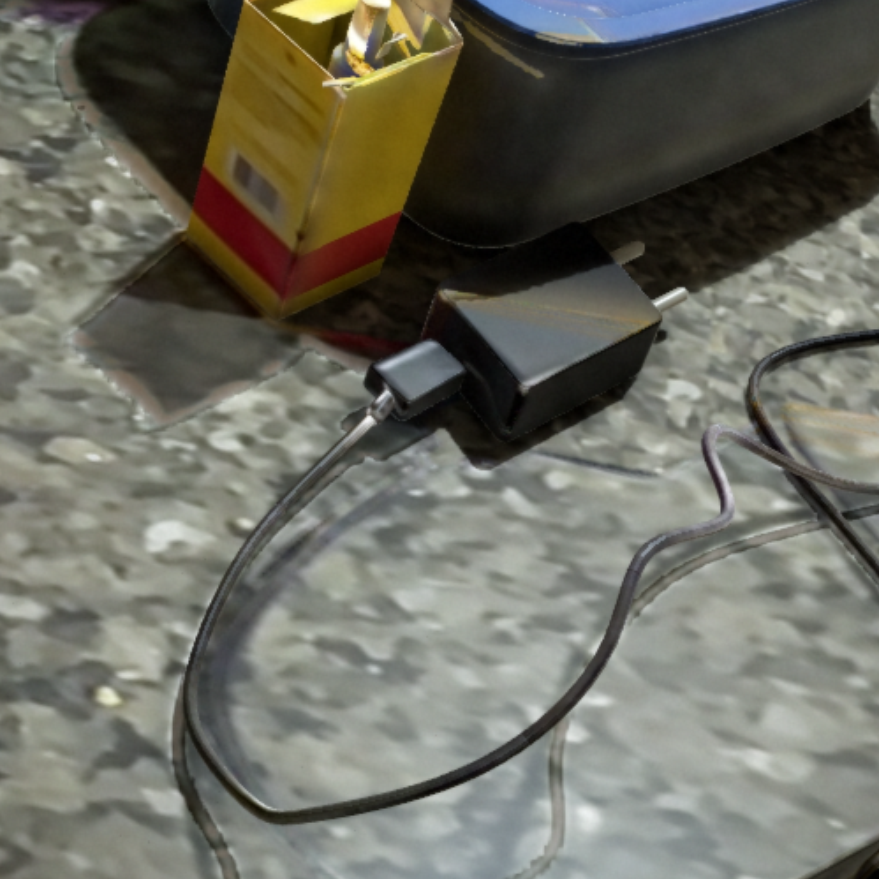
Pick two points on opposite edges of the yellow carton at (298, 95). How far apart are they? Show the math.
Real size ≈ 5.2 cm
Opposite edges: (227, 70), (426, 142)
Size in the image = √((426 − 227)² + (142 − 70)²) = 212 px
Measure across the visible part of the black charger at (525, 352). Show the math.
Real size ≈ 4.3 cm
Opposite edges: (479, 264), (559, 415)
Size in the image = √((559 − 479)² + (415 − 264)²) = 171 px
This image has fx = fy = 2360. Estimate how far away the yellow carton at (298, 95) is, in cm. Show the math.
Distance = focal length × real size / size in the image = 2360 × 5.2 / 212 = 57.9 cm
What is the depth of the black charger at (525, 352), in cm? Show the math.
Distance = focal length × real size / size in the image = 2360 × 4.3 / 171 = 59.3 cm
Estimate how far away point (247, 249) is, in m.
0.58
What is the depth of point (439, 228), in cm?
62.2
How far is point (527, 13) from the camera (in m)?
0.56
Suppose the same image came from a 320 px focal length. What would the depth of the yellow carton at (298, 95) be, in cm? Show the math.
Distance = focal length × real size / size in the image = 320 × 5.2 / 212 = 7.8 cm
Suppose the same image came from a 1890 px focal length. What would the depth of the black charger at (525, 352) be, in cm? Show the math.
Distance = focal length × real size / size in the image = 1890 × 4.3 / 171 = 47.5 cm
